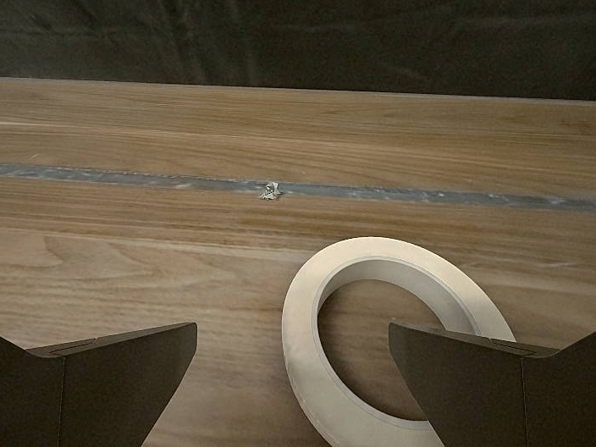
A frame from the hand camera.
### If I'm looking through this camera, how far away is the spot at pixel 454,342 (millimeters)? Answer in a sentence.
Relative to the camera, the spot at pixel 454,342 sits at a depth of 60 millimeters.

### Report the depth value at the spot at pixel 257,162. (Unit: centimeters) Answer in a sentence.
The distance from the camera to the spot at pixel 257,162 is 27.3 centimeters.

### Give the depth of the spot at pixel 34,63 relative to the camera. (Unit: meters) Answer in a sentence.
In camera coordinates, the spot at pixel 34,63 has a depth of 0.436 meters.

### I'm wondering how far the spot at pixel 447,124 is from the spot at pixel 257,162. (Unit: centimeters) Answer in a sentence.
A straight line from the spot at pixel 257,162 to the spot at pixel 447,124 would be 25.8 centimeters long.

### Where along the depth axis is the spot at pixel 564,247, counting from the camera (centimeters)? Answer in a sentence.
From where the picture was taken, the spot at pixel 564,247 is about 19.7 centimeters away.

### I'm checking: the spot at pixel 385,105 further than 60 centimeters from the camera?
No

